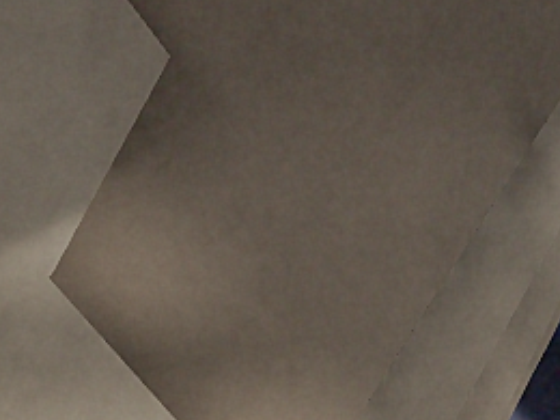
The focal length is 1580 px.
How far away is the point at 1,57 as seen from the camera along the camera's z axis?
209 millimetres

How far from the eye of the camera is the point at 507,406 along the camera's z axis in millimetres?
323

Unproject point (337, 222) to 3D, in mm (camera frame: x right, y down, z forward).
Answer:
(10, 2, 270)

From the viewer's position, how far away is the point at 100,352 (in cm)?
22.5

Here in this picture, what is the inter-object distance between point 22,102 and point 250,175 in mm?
52

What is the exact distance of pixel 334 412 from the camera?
0.275 metres

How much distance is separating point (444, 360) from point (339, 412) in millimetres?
33

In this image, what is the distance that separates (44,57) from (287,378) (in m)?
0.078

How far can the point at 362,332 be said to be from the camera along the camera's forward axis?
0.278m

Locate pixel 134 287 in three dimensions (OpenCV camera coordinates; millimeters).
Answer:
(-22, 12, 239)

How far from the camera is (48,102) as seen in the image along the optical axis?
21.6cm

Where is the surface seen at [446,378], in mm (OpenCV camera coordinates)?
(31, 32, 302)

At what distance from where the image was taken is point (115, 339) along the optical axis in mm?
237

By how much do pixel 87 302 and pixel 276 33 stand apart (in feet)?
0.181

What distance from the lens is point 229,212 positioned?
0.252 meters

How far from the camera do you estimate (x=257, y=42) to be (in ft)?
0.825
